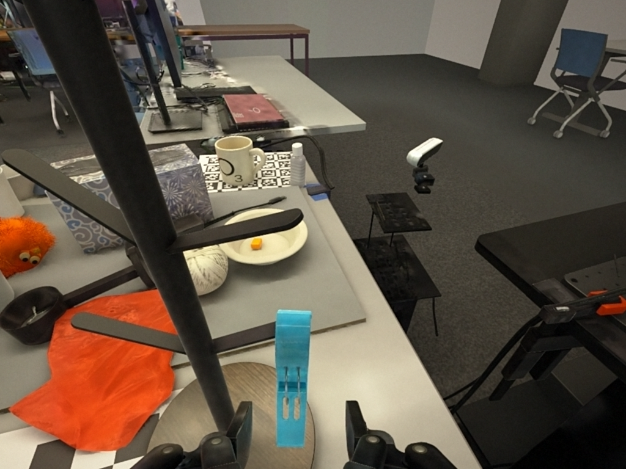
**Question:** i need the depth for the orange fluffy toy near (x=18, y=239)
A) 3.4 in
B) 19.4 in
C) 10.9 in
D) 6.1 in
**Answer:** B

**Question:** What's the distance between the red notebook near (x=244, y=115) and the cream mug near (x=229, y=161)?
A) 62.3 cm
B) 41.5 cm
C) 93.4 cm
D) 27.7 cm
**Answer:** B

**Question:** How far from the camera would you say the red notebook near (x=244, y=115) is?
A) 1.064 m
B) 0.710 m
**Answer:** A

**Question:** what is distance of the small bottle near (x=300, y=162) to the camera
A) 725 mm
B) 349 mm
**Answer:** A

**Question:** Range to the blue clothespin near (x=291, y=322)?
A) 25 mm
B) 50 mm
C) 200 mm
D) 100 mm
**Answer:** C

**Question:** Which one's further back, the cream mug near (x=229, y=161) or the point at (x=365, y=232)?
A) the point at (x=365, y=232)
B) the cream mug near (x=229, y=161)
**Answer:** A

